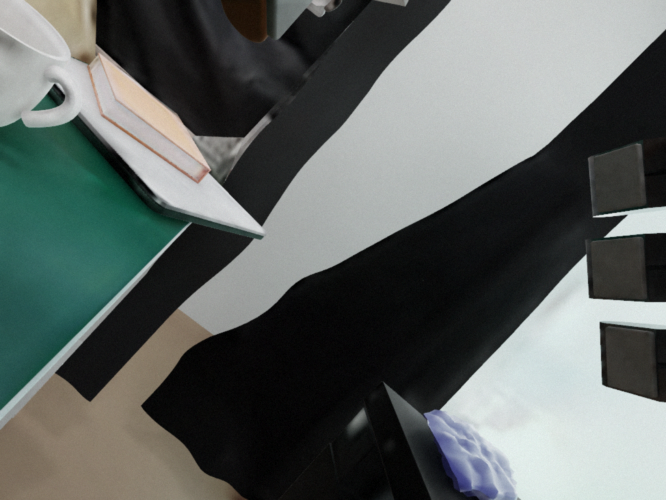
Quick one: how much further out is the light gray slab seen at (204, 196) than pixel (101, 170)? Report lengths in cm. Leave out the unit.
17.3
How far does the orange book seen at (147, 125) lie from the point of view of this shot? Report lengths in cm. Leave out the unit.
54.3
How far is pixel (153, 163) from me, looking through this camera? Report lengths in cm. Leave out the unit.
52.4
At what distance from the camera does pixel (140, 183) appear? Report lengths in cm. Leave out the unit.
44.1
I want to know how far pixel (255, 232) is from the camera. Report lengths in cm. Leave out the unit.
68.2
So how far away from us is pixel (39, 298) in this picture? Report lengths in cm. Leave out the unit.
22.2
How far does pixel (152, 256) lie from the point of view of this shot? Report lengths in cm. Leave out the unit.
36.2
If I drew a straight line from the orange book seen at (147, 125) to the light gray slab seen at (204, 196), how long would it be? Report lengths in cm. Leave out the unit.
12.0
